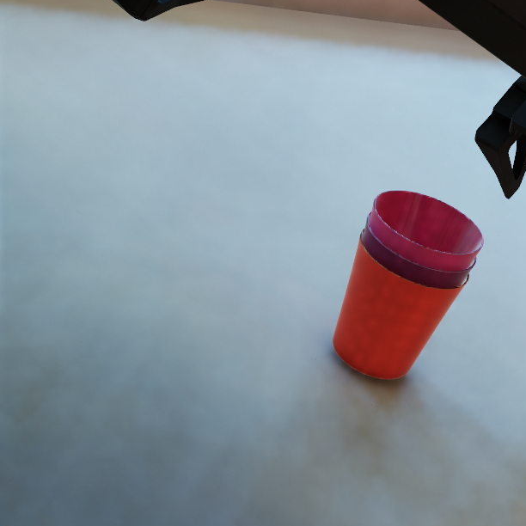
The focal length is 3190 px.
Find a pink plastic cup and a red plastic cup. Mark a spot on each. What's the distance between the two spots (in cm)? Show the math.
Pink plastic cup: pixel (433, 221), depth: about 216.1 cm
Red plastic cup: pixel (389, 313), depth: about 211.4 cm
Offset across the image: about 6.7 cm
Depth offset = 216.1 - 211.4 = 4.7 cm
Straight-line distance = sqrt(offset across the image^2 + depth offset^2) = sqrt(6.7^2 + 4.7^2) = 8.2 cm
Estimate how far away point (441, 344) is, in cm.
222.8
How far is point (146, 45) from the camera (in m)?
2.455
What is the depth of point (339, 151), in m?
2.430
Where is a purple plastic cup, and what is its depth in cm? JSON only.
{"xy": [402, 266], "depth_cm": 209.6}
